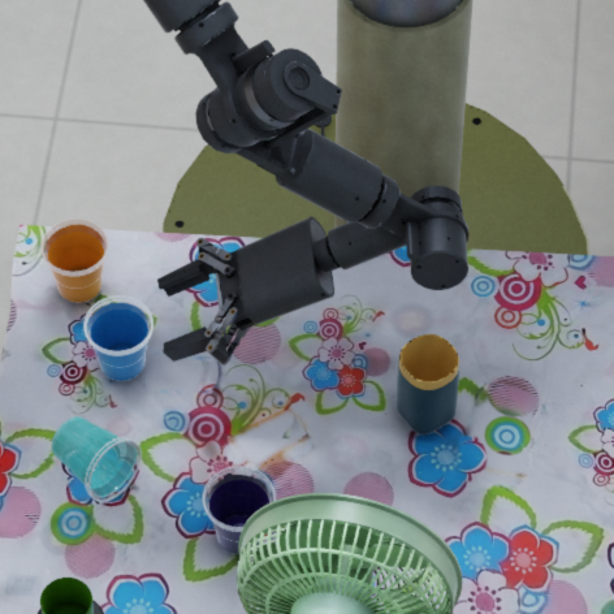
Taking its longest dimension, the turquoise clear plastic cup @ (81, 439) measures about 0.10 m.
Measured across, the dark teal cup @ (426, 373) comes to 0.07 m.
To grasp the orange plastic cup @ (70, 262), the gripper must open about 0.07 m.
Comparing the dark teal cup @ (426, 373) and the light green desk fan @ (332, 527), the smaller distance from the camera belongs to the light green desk fan.
